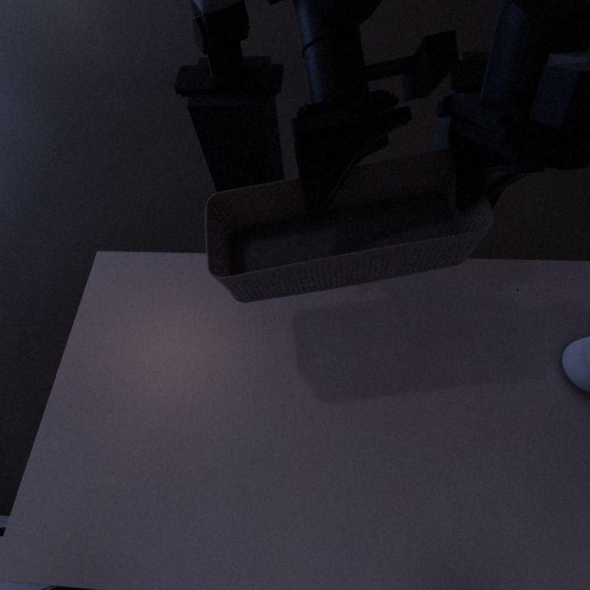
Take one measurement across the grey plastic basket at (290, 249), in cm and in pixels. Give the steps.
Physical size ≈ 25.5 cm
Opposite edges: (206, 254), (488, 199)
Apparent size = sqrt((488 - 206)^2 + (254 - 199)^2) = 287 px
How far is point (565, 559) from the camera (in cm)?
38.3
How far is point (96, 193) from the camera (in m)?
1.64
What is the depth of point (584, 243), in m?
1.40
